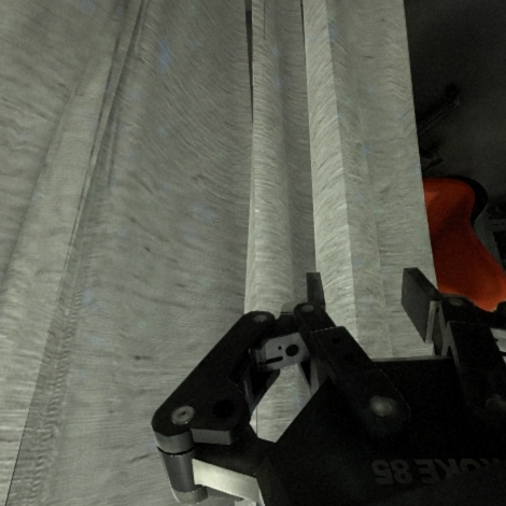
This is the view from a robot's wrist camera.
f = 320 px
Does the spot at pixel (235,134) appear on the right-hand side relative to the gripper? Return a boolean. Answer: False
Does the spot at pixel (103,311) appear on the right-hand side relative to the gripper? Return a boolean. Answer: False
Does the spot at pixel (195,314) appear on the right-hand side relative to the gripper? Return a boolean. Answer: False
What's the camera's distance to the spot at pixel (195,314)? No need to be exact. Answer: About 0.32m
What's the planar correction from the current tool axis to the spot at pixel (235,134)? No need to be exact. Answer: 0.12m to the left, then 0.08m up
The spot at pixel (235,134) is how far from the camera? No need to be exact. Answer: About 0.47m
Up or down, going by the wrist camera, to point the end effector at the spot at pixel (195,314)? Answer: Down
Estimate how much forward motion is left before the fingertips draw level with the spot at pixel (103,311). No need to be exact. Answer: About 0.05m
